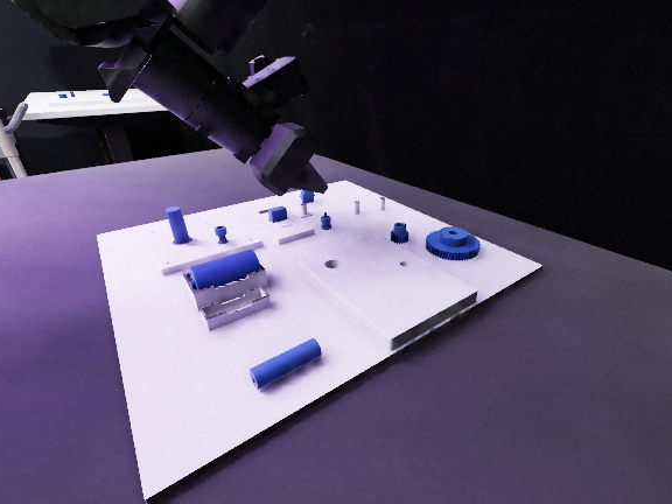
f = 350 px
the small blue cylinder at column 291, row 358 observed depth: 24.6 centimetres
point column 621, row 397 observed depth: 22.2 centimetres
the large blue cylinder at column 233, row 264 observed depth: 33.2 centimetres
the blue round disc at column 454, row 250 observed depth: 37.8 centimetres
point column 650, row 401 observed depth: 21.7 centimetres
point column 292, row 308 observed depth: 31.8 centimetres
